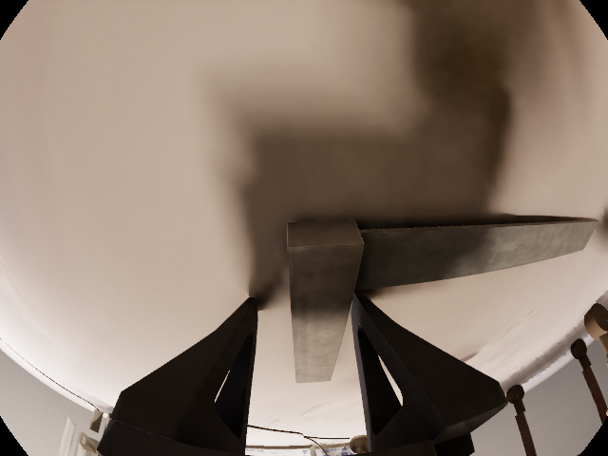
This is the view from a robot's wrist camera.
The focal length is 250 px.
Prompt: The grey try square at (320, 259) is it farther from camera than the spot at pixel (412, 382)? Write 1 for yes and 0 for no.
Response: 1

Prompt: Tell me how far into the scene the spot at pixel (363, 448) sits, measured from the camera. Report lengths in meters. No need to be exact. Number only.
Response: 0.49

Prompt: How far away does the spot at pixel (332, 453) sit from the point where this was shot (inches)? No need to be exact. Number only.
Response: 25

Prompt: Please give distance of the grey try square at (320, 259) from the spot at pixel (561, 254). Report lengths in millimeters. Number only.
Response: 177

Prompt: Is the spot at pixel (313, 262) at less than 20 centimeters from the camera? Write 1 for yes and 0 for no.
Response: 1

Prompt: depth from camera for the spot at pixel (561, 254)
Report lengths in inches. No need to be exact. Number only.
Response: 4

